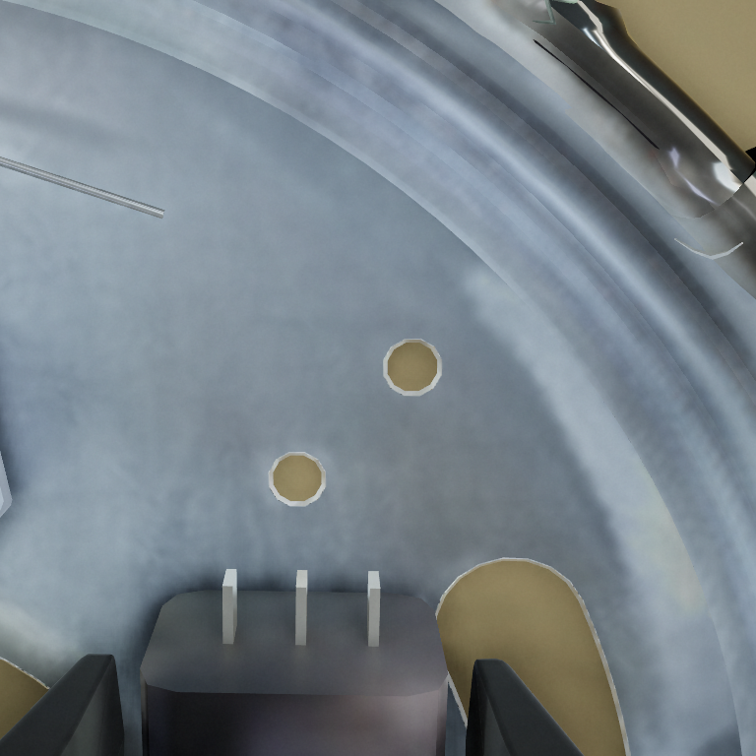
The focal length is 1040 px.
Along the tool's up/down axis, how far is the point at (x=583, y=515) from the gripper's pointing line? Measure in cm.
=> up: 1.6
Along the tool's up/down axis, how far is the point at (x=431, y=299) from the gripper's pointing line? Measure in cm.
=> up: 3.8
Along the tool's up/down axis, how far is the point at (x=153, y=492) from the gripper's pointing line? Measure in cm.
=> up: 1.8
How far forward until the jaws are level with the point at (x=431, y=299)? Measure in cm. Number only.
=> 1.8
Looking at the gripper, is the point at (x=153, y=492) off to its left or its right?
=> left
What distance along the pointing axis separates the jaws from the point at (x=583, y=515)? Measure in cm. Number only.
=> 1.1
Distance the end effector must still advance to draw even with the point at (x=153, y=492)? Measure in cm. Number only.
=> 1.2
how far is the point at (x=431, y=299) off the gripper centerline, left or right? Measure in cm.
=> right: 1.4
